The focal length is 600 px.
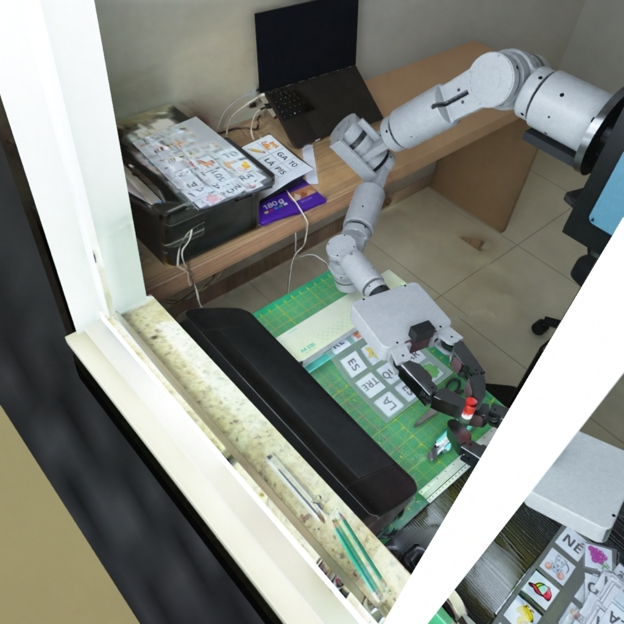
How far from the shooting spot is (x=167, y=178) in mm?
1476

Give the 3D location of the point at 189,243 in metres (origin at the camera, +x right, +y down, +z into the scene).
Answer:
(-0.309, -0.172, 1.502)

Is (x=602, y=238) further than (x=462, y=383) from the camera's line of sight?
No

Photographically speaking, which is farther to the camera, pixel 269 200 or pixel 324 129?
pixel 324 129

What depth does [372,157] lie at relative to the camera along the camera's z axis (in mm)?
1414

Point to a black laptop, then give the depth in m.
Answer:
(319,24), 1.889 m

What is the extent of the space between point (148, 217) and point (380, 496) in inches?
34.26

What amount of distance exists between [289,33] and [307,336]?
41.11 inches

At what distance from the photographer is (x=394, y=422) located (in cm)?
127.5

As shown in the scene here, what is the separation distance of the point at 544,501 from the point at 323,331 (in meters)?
0.60

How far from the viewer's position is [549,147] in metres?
1.18

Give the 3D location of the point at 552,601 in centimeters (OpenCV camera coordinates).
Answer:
(42.4, 51.1, 105.3)

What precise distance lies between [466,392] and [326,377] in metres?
0.38

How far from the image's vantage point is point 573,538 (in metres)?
1.14

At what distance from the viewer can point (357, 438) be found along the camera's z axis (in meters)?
1.13

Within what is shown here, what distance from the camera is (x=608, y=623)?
1.03m

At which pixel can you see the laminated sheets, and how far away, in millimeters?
[227, 178], 1493 millimeters

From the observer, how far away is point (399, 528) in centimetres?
111.9

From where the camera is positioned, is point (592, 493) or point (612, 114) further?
point (612, 114)
